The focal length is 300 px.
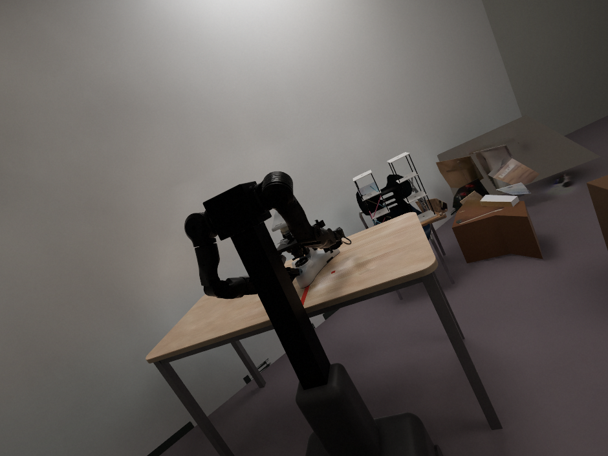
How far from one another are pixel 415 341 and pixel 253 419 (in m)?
1.076

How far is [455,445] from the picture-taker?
3.943 ft

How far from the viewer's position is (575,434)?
1059 mm

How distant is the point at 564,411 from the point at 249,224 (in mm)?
1322

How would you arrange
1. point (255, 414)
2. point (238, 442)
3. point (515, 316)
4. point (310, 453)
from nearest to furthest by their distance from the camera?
1. point (310, 453)
2. point (515, 316)
3. point (238, 442)
4. point (255, 414)

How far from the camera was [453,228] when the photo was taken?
84.63 inches

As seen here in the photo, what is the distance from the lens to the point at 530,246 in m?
1.912

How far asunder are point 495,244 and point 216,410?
222.4cm

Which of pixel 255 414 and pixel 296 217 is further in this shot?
pixel 255 414

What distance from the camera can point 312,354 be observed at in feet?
3.264

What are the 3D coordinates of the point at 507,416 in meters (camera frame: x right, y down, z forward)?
(0.790, 0.733, 1.207)

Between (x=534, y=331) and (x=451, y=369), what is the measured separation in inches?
16.96

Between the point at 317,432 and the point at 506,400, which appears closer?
the point at 317,432

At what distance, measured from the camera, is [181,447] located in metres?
1.919

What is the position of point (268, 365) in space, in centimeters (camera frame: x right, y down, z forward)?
(-26.5, 101.9, 225.9)

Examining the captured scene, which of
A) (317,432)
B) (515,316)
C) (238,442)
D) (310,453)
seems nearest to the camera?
(317,432)

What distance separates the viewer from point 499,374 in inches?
54.10

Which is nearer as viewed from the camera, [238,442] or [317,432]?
[317,432]

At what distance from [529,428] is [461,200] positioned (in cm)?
189.9

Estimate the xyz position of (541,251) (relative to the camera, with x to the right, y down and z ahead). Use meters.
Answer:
(1.484, 0.150, 1.929)

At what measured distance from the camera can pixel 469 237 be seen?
2133mm

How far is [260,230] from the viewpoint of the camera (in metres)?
0.976

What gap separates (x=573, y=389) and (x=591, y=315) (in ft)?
1.402
